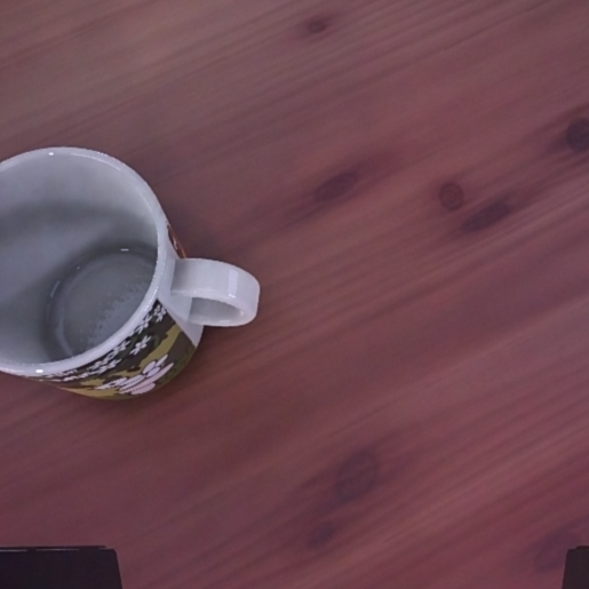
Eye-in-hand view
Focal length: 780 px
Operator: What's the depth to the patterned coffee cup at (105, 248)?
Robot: 334mm
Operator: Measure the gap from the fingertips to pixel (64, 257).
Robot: 248mm
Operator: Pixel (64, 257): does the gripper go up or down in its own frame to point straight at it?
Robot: down
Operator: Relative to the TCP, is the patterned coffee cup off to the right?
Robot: no
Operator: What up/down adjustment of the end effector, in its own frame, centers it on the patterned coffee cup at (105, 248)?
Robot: down: 33mm
